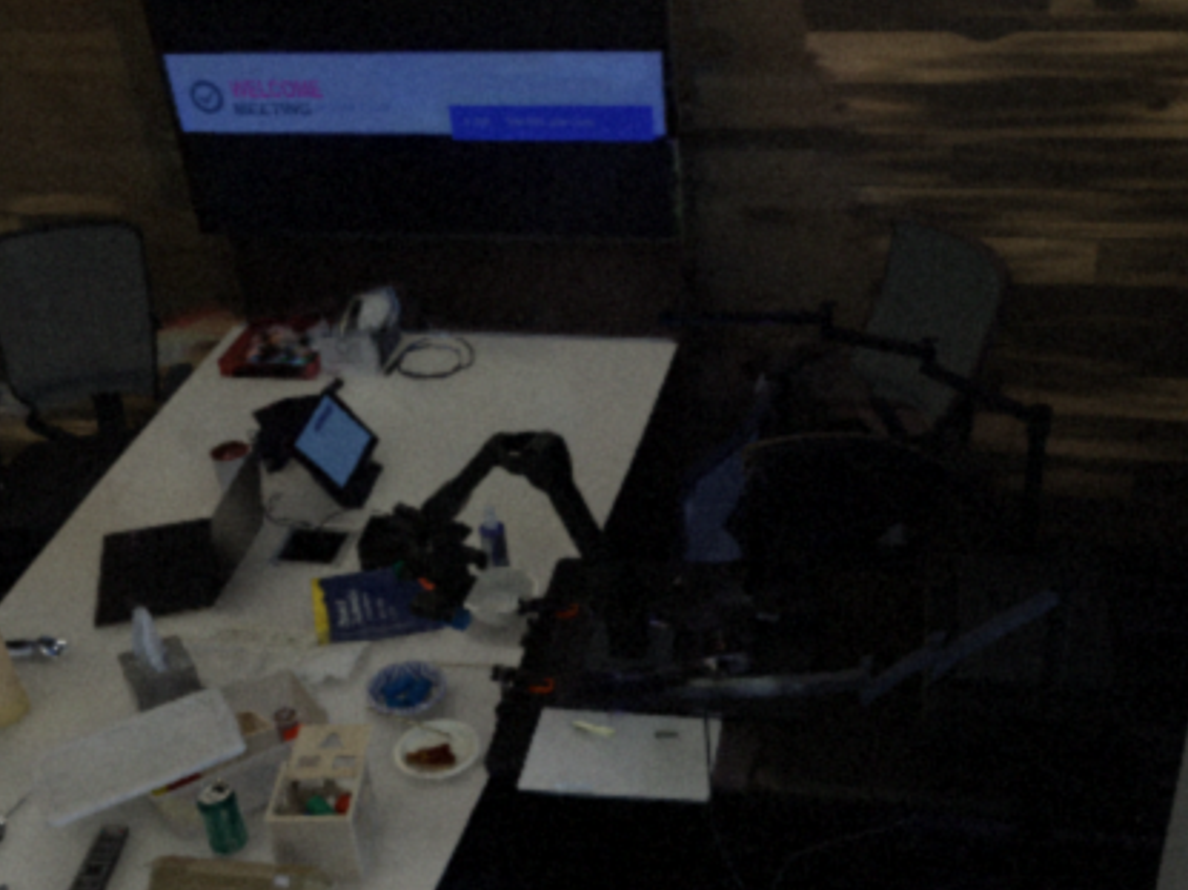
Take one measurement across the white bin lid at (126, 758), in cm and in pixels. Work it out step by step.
Real span: about 33.8 cm
Opposite edges: (34, 794), (234, 717)
Span in the image = sqrt((234 - 34)^2 + (794 - 717)^2) = 214 px
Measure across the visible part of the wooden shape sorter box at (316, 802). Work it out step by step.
Real span: about 16.9 cm
Opposite edges: (269, 802), (375, 802)
Span in the image = 375 - 269 = 106 px
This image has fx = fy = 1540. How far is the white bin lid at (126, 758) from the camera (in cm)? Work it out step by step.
Depth = focal length * real span / span in the image = 1540 * 33.8 / 214 = 243.2 cm
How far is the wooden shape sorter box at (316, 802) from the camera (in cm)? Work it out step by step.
Depth = focal length * real span / span in the image = 1540 * 16.9 / 106 = 245.5 cm
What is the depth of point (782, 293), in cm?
413.0
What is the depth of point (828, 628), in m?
2.710
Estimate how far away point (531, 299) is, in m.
3.946
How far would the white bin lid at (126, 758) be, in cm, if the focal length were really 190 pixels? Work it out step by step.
Depth = focal length * real span / span in the image = 190 * 33.8 / 214 = 30.0 cm
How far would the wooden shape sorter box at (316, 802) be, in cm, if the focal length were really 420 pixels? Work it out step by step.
Depth = focal length * real span / span in the image = 420 * 16.9 / 106 = 67.0 cm
